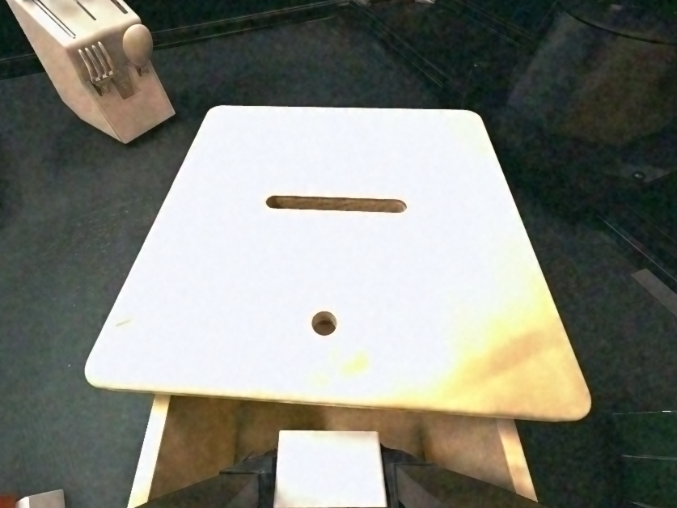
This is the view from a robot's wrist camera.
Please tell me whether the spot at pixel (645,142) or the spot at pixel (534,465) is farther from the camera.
the spot at pixel (645,142)
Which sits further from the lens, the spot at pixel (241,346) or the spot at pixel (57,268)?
the spot at pixel (57,268)
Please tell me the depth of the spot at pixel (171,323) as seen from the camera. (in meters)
0.088 m
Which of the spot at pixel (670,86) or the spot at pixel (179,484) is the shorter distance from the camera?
the spot at pixel (179,484)
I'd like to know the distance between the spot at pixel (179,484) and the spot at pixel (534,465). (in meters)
0.184 m
